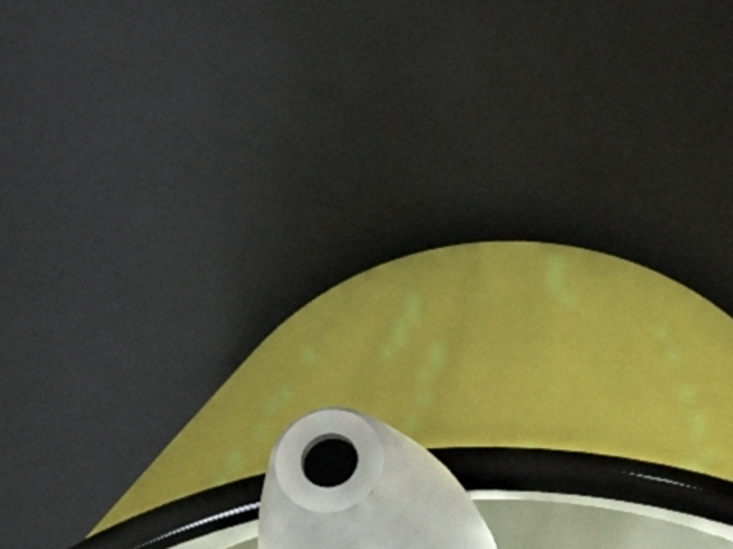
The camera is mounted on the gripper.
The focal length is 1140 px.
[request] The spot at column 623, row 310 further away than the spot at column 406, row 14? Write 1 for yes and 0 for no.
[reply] 0
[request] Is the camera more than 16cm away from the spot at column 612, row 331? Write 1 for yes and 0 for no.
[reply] 0
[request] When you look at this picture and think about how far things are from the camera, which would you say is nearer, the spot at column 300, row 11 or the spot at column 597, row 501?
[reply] The spot at column 597, row 501 is closest.
